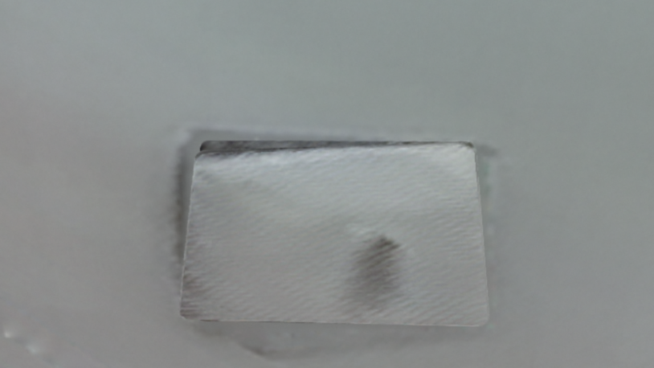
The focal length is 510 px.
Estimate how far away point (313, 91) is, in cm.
18.1
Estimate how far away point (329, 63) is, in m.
0.177
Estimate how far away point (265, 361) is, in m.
0.223
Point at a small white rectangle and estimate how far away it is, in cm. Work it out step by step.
Position in the image: (386, 256)
Edge pixels: (186, 233), (482, 233)
Span in the image = 482 − 186 = 296 px
Actual span ≈ 11.3 cm
Distance from the camera = focal length × actual span ÷ span in the image = 510 × 11.3 ÷ 296 = 19.5 cm
